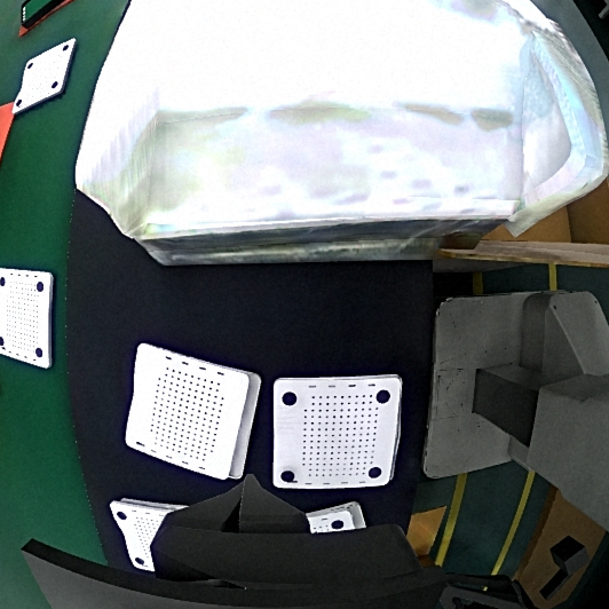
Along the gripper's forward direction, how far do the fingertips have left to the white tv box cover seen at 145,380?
4.5 in forward.
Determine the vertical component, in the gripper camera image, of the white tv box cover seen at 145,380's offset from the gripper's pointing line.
0.9 in up.
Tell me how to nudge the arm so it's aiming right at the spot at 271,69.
It needs 0.4 in to the right and 9.4 in up.
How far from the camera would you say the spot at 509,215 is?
It's roughly 8.1 in from the lens.
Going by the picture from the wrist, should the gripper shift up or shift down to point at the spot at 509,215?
That's a move up.
